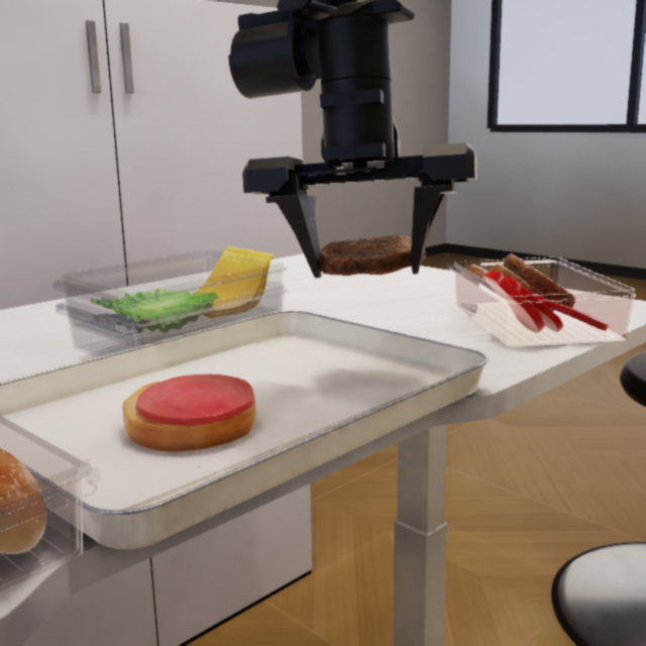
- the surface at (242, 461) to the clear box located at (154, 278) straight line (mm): 377
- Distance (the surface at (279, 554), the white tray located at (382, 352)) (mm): 1139
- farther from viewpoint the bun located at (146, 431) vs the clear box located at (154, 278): clear box
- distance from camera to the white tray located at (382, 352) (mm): 728
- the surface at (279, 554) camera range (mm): 1743
